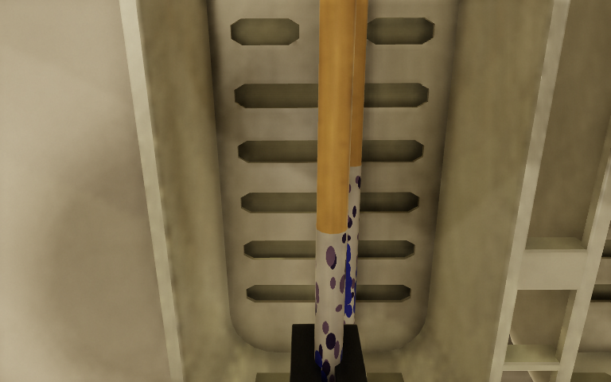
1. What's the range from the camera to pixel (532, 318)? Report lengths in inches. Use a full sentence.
Measured from the camera, pixel (532, 318) is 5.4 inches away.
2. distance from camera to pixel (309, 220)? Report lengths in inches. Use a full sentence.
Along the camera's viewing axis, pixel (309, 220) is 5.8 inches out.
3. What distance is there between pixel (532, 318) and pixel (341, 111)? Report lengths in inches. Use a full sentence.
Between pixel (532, 318) and pixel (341, 111), the distance is 4.6 inches.
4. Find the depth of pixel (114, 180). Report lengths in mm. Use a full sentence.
The depth of pixel (114, 180) is 148 millimetres.
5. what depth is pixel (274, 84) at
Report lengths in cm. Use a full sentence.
The estimated depth of pixel (274, 84) from the camera is 13.6 centimetres.
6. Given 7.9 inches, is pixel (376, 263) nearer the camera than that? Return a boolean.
true
